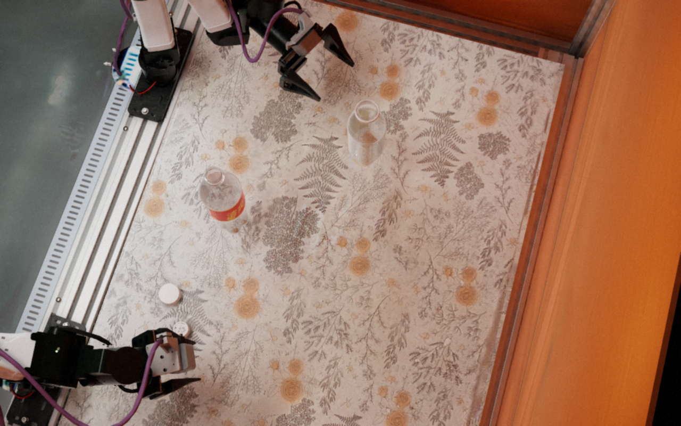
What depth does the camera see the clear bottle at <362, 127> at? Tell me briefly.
About 1.63 m.
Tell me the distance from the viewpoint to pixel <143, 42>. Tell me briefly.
Around 1.67 m.
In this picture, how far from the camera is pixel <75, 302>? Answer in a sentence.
The depth is 1.72 m.
